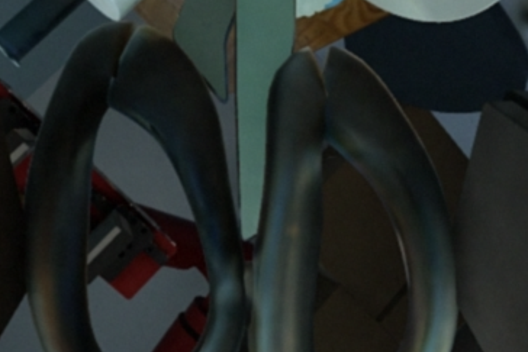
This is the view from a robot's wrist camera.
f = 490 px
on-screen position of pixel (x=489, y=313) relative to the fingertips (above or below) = below
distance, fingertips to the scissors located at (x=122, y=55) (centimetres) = 2.5
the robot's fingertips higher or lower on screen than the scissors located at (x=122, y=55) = lower
